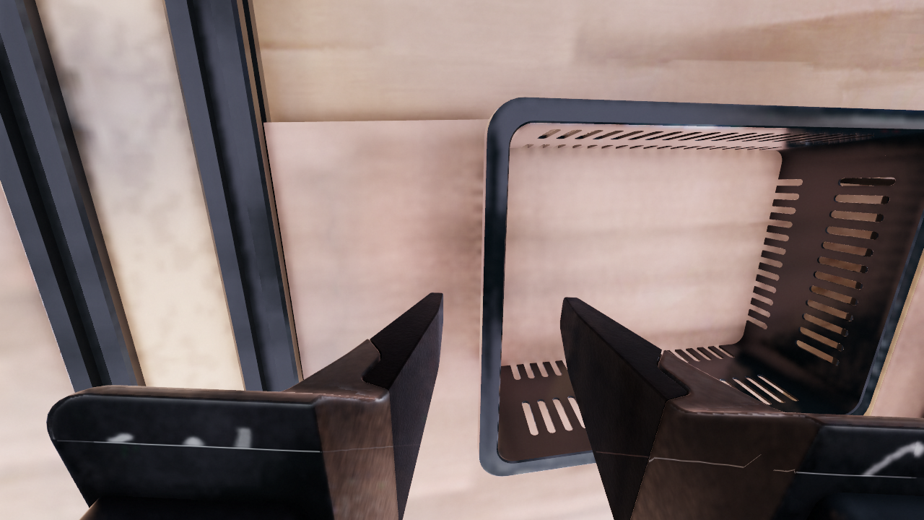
Question: To reach the black basket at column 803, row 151, how far do I go left or right, up or down, forward or back?
Answer: right 5.0 inches / up 1.4 inches / forward 2.8 inches

Question: To reach the surface at column 518, row 347, how far do I go left or right, up or down, forward or back?
Answer: right 0.5 inches / down 1.7 inches / forward 1.7 inches

Question: Would you say the surface at column 660, row 299 is left or right of the gripper?
Answer: right

Question: gripper to the surface at column 106, row 289: go left or go right?
Answer: left

